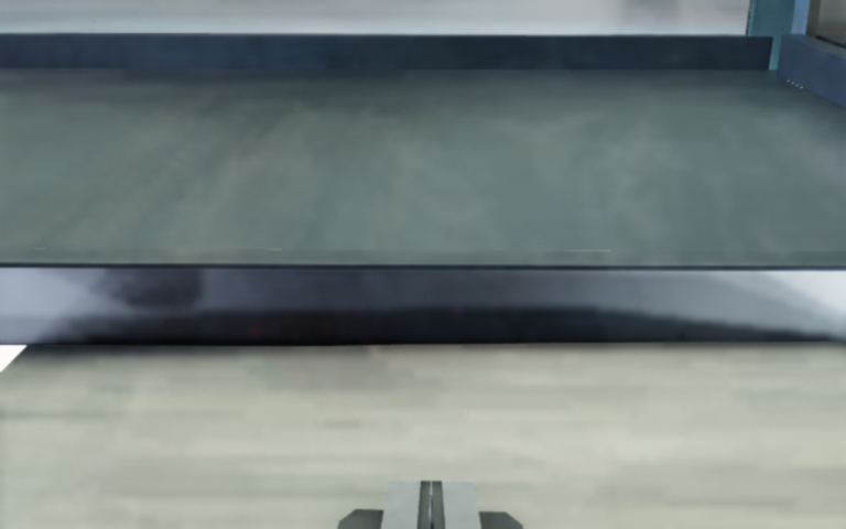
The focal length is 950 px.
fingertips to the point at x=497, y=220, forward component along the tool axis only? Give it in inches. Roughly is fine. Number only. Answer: 6
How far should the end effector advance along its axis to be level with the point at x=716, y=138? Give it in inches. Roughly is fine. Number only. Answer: 10
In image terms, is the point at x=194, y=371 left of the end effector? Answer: yes
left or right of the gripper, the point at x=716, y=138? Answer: right
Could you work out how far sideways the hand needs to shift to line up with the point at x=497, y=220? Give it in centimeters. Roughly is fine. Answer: right 2
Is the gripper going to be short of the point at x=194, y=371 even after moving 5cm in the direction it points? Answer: yes
